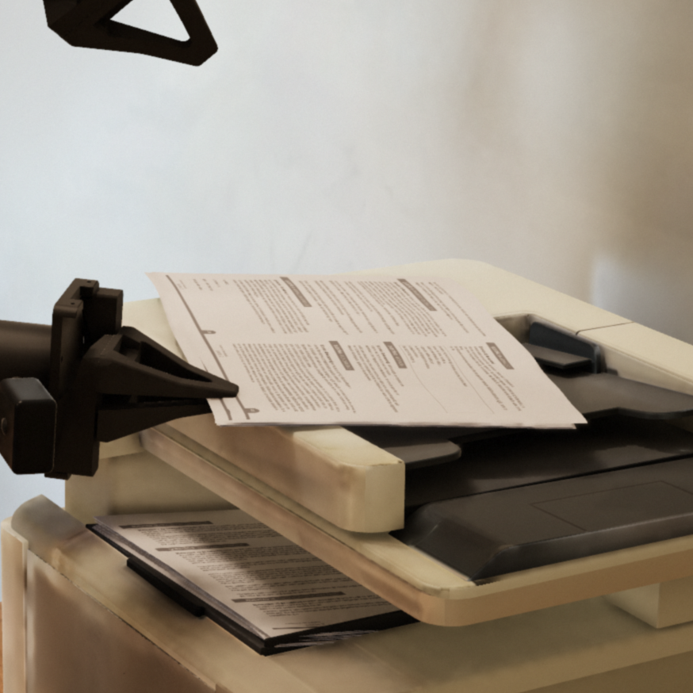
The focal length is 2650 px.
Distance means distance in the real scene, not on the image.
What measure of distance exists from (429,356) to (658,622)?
0.213m

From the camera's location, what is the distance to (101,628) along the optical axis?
61.75 inches

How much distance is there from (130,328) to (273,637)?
198mm

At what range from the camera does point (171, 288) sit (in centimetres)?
168.6

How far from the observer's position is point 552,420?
1.494 m

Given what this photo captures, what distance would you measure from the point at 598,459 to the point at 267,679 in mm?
235

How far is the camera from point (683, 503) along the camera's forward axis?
145.5 centimetres

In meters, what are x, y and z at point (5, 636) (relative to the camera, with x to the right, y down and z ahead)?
(-0.218, 0.185, 1.688)

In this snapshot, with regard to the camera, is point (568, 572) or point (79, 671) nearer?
point (568, 572)

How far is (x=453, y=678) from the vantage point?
1.440 m

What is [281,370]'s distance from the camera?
1.540 meters

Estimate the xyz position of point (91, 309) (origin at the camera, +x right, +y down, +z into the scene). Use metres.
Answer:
(-0.145, -0.021, 1.502)

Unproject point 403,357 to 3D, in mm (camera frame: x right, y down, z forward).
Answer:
(34, 7, 1582)

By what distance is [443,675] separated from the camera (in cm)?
144.1

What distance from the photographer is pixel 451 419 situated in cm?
148.2

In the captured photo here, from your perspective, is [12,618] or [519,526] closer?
[519,526]

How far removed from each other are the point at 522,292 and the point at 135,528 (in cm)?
31.3

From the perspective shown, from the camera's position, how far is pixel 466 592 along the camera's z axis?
1.366m

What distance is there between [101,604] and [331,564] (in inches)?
7.21

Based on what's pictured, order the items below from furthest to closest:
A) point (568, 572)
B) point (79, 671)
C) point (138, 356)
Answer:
point (79, 671) > point (138, 356) > point (568, 572)

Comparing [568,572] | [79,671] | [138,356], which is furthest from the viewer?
[79,671]

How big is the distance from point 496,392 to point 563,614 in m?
0.133

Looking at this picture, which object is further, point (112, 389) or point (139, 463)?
point (139, 463)
